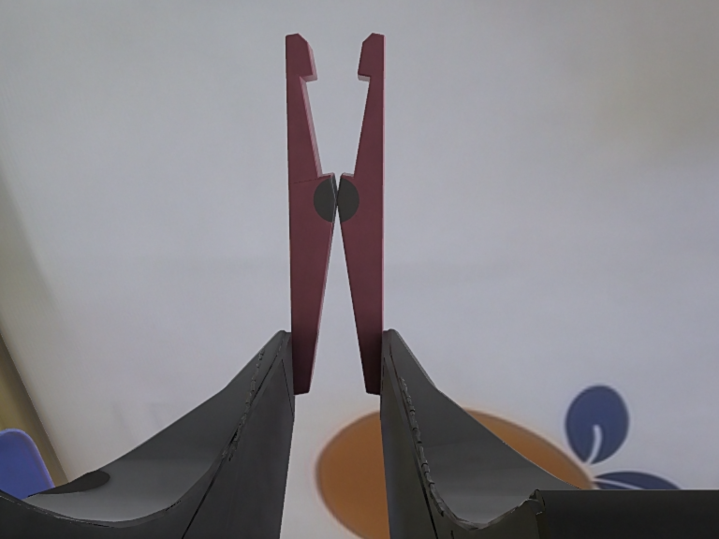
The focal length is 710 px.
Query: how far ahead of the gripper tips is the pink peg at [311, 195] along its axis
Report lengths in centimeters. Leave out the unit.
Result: 1.6
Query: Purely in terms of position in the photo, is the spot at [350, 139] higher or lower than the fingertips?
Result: higher
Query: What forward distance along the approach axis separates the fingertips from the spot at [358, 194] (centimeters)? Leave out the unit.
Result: 1.6
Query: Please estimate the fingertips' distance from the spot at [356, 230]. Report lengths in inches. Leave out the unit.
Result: 0.8
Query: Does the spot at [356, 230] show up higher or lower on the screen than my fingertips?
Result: higher
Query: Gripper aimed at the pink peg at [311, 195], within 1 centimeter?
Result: no
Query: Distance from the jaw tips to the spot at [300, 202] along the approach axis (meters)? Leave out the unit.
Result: 0.015
